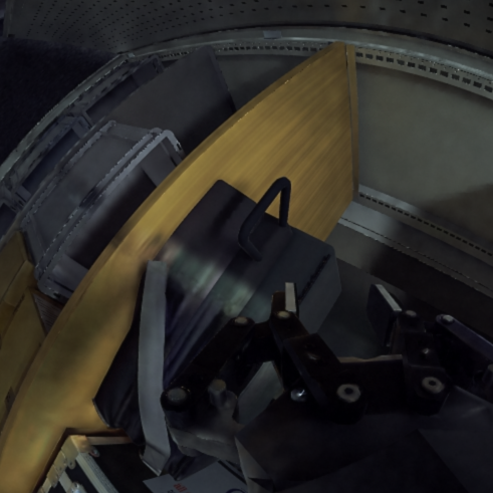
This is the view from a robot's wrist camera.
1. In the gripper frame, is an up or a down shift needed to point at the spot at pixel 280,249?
Move the gripper down.
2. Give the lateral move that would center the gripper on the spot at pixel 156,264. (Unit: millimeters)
From here, 202 millimeters left.
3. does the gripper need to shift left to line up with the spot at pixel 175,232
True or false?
True.
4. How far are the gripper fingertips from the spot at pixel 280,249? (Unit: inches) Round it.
Approximately 11 inches.
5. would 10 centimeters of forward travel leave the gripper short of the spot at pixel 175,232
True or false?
True.
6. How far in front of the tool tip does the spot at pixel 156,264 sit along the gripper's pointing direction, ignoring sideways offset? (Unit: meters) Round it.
0.18 meters from the fingertips.
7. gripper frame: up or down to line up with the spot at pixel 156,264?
It's down.
